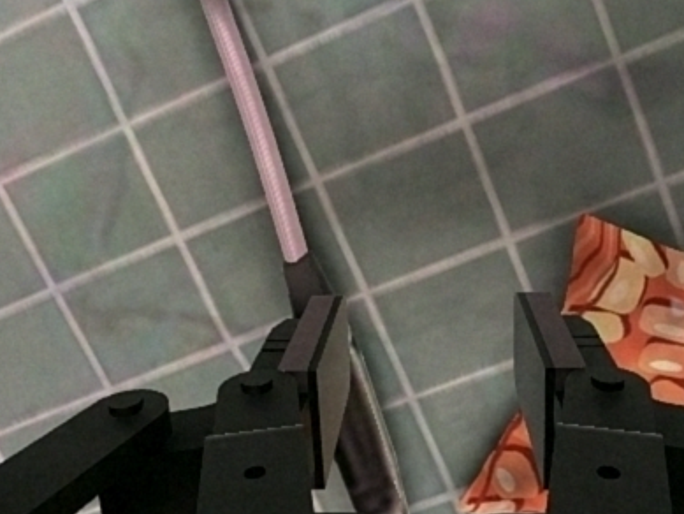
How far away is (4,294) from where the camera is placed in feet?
0.819

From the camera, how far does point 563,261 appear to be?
22.5cm

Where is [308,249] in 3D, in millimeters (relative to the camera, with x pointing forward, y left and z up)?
(233, 10, 3)

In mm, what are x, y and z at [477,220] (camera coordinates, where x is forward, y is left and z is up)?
(224, -42, 11)

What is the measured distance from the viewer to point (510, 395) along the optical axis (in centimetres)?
24.0

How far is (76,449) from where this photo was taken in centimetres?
10.2

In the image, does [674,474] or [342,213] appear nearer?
[674,474]

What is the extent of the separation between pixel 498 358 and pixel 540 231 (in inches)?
1.73

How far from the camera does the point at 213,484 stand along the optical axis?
0.083 metres

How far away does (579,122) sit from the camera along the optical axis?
0.211 m

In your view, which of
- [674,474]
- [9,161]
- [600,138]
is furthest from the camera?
[9,161]

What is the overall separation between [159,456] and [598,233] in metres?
0.138

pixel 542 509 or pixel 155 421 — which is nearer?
pixel 155 421

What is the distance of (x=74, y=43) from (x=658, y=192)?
180 millimetres

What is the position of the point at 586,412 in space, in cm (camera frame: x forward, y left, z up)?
(10.1, -3.4, -2.1)

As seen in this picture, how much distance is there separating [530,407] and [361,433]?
0.109 metres

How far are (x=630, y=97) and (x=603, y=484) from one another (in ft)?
0.516

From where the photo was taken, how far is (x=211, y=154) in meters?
0.227

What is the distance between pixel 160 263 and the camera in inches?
9.44

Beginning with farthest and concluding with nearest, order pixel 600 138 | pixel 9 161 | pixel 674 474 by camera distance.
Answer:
1. pixel 9 161
2. pixel 600 138
3. pixel 674 474

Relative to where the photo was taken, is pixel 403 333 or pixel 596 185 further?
pixel 403 333

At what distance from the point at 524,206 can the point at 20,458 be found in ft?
0.526

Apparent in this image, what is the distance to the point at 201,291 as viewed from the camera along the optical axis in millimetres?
241
